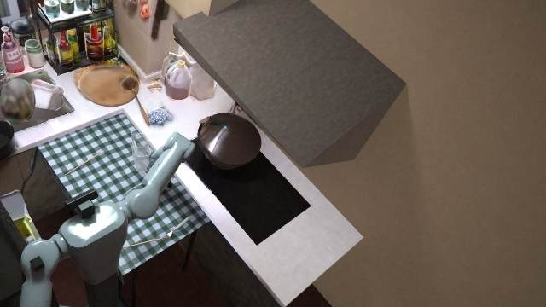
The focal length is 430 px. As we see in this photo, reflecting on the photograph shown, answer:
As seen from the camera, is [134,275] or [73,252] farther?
[134,275]

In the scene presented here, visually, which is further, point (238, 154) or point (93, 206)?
point (238, 154)

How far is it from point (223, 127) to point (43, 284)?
120.1 centimetres

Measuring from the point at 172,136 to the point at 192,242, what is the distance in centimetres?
92.7

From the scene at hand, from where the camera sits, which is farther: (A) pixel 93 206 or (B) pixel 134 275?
(B) pixel 134 275

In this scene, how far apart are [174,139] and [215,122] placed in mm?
633

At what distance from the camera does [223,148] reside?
230.1 centimetres

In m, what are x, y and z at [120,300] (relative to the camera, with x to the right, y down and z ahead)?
(-0.884, 0.854, 2.502)

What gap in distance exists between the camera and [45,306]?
4.699 ft

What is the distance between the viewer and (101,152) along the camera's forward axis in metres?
2.38

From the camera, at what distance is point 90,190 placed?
1550 mm

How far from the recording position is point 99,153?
2.37 metres

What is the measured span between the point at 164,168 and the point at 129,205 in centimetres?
19.6

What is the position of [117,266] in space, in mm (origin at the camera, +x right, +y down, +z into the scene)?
(-666, 483, 1844)

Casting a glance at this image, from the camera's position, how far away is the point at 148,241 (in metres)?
2.14

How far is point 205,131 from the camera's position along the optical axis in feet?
7.72

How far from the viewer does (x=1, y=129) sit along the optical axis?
220.2 centimetres
